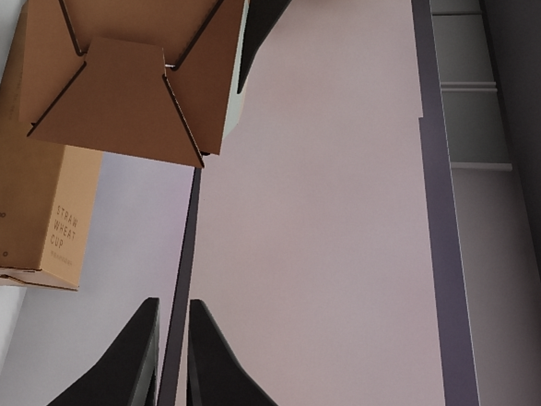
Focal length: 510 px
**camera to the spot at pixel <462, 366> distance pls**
371 millimetres

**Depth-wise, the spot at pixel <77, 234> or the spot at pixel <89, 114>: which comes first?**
the spot at pixel <89, 114>

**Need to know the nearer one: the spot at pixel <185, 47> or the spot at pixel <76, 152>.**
the spot at pixel <185, 47>

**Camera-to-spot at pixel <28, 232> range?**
310 millimetres

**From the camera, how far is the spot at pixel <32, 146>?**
330 millimetres

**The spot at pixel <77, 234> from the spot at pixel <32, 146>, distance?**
71 millimetres

